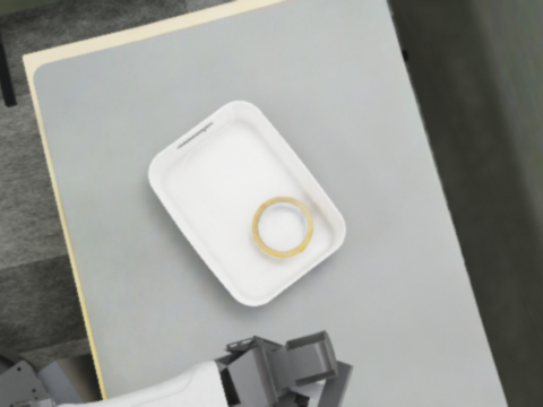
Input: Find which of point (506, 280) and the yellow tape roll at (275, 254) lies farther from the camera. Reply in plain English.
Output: point (506, 280)
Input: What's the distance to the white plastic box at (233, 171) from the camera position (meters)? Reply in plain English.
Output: That's 1.40 m.
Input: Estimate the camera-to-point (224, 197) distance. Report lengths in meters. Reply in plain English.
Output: 1.40 m.
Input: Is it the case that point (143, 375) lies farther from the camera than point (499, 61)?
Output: No
